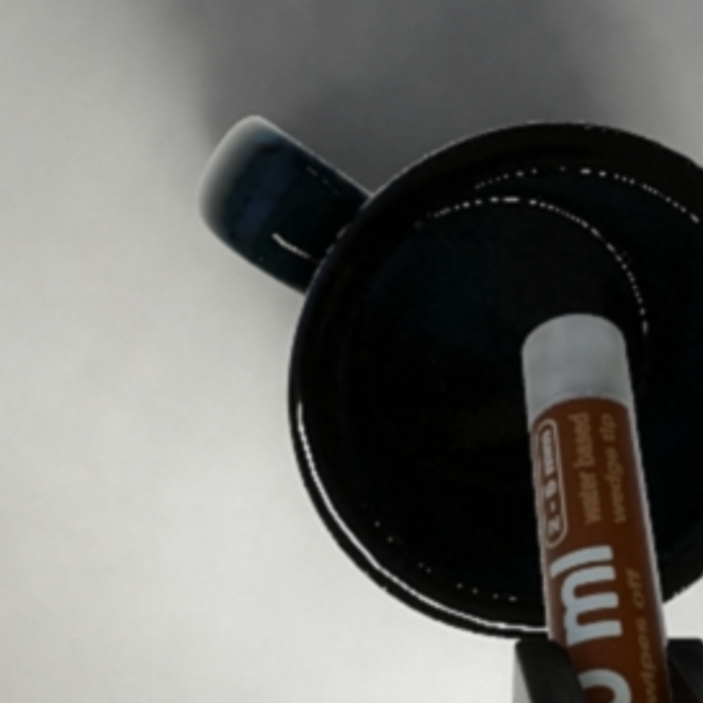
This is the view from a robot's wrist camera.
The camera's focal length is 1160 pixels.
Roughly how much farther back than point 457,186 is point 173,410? Approximately 100 millimetres.
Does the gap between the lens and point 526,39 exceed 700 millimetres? Nope.
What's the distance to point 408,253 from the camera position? Approximately 304 millimetres.
